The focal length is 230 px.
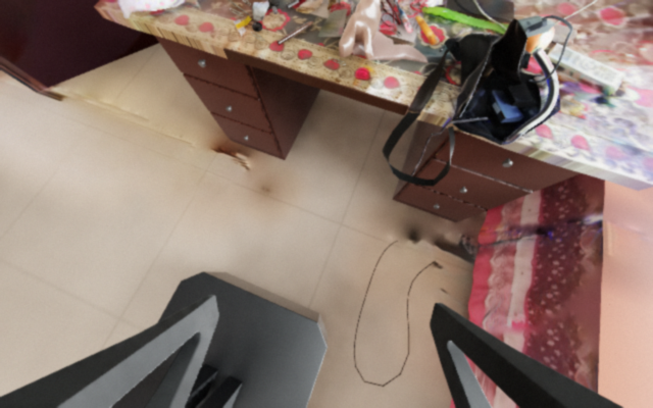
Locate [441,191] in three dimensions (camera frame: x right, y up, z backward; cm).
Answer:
(47.4, 5.3, -93.6)

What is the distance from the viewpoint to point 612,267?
557 mm

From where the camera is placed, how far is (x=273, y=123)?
1.004 m

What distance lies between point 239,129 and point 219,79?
1.063 ft

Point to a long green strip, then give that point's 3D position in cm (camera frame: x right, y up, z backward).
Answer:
(462,17), at (34.7, 47.4, -57.6)

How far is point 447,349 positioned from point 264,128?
1.056 meters

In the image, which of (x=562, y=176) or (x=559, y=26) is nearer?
(x=559, y=26)

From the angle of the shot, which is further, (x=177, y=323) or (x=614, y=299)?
(x=614, y=299)

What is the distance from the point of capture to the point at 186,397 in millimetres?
84

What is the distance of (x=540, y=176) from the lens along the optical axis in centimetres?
65.7

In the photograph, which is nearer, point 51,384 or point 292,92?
point 51,384

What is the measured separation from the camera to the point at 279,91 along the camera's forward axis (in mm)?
941

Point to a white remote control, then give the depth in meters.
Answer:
(585,65), 0.517 meters

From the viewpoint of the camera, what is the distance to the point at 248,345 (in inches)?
31.65

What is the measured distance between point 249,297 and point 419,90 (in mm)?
855

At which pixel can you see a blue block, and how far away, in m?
(503,115), 0.459 m

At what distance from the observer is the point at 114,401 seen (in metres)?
0.056

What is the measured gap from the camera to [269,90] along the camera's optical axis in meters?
0.870

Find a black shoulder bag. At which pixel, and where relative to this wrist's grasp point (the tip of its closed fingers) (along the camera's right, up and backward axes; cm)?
(473, 59), offset (33.1, 37.2, -40.2)

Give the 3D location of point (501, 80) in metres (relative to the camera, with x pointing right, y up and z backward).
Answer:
(0.365, 0.259, -0.473)

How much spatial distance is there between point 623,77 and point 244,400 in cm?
135.1
